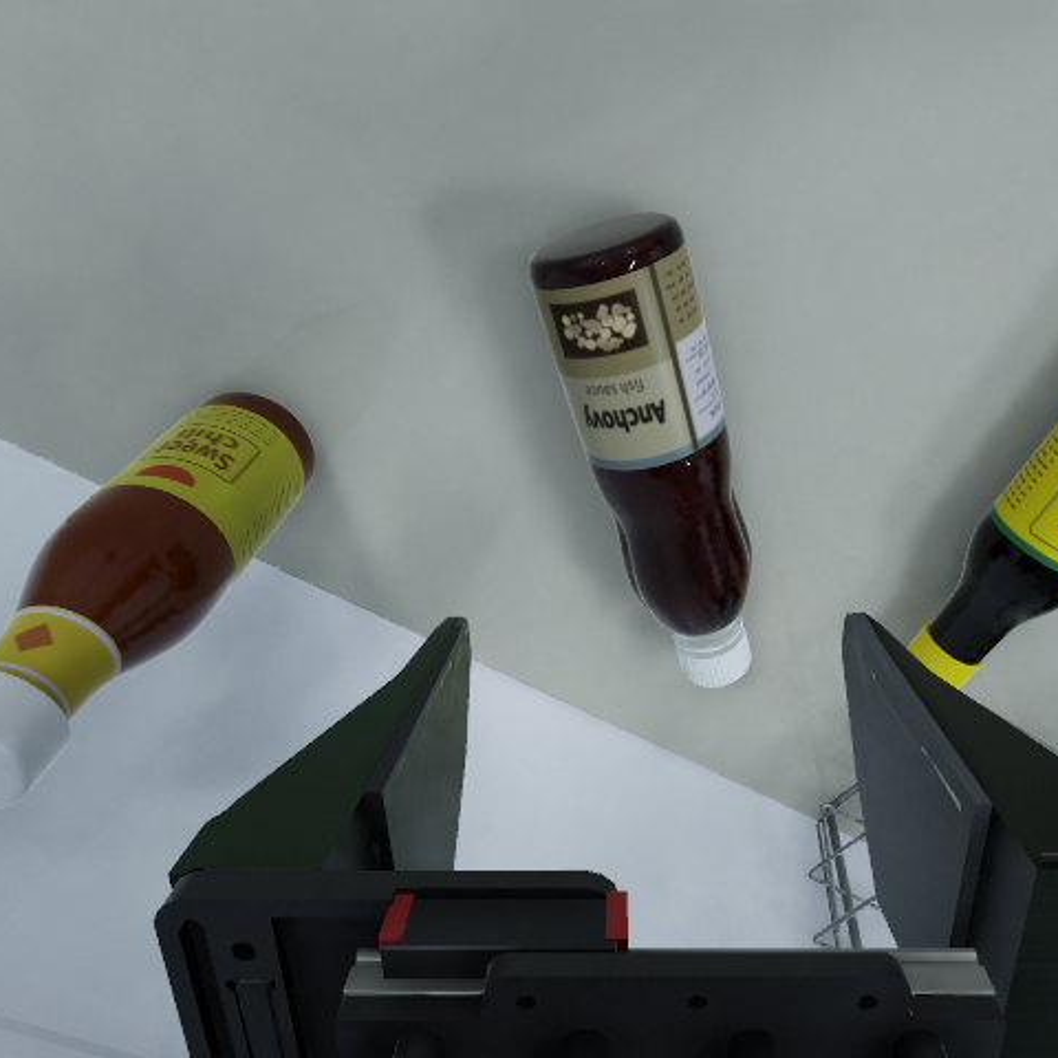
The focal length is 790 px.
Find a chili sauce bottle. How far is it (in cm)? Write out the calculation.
Position in the image: (164, 536)
Edges: (90, 496), (209, 614)
Apparent size = sqrt((209 - 90)^2 + (614 - 496)^2) = 168 px
Real size ≈ 5.0 cm
Depth = focal length * real size / apparent size = 790 * 5.0 / 168 = 23.5 cm
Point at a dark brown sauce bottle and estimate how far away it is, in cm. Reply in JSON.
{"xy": [657, 441], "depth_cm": 26.2}
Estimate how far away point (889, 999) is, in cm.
9.2
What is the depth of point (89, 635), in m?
0.214
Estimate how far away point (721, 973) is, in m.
0.091
